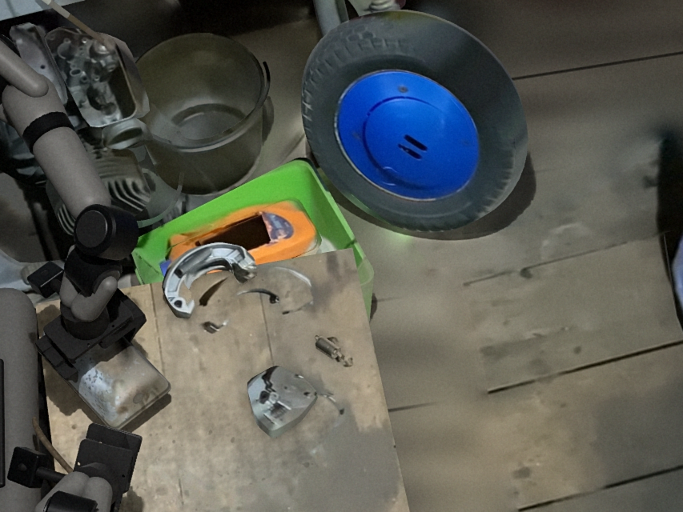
Seen from the camera, the grey brake shoe at (201,266) lies at a depth of 2.64 m.
The wheel at (412,145) lies at roughly 2.77 m from the camera.
The range from the camera to the spot at pixel (57,80) is 2.79 m.
